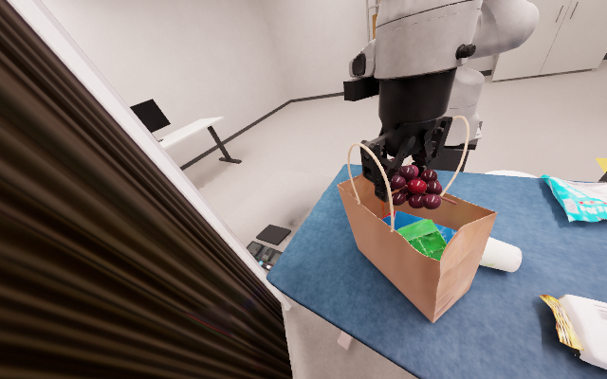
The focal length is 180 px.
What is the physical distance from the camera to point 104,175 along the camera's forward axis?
33.7cm

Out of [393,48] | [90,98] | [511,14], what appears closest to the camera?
[393,48]

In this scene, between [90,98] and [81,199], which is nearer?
[81,199]

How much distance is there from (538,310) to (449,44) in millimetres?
485

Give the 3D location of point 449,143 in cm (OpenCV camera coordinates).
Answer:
(57.7, -18.2, 72.4)

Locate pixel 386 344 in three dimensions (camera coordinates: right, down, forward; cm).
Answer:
(15.9, 29.7, 35.0)

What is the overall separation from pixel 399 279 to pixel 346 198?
0.193 metres

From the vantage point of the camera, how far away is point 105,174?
13.35 inches

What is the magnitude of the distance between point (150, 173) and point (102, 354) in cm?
35.1

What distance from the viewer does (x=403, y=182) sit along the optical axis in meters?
0.260

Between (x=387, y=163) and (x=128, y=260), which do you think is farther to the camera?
(x=128, y=260)

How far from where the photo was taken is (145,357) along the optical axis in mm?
285

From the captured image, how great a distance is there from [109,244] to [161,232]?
0.115m

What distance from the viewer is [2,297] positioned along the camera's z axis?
0.184 m

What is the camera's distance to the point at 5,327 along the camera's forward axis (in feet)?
0.589

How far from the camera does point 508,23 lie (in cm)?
48.3

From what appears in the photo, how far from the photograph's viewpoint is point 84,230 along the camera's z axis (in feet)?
0.900

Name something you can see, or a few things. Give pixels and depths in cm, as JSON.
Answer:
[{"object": "flat black square", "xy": [270, 233], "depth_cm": 161.5}, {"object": "brown paper bag", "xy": [455, 272], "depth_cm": 27.5}, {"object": "dark red grapes", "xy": [401, 178], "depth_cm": 26.1}]
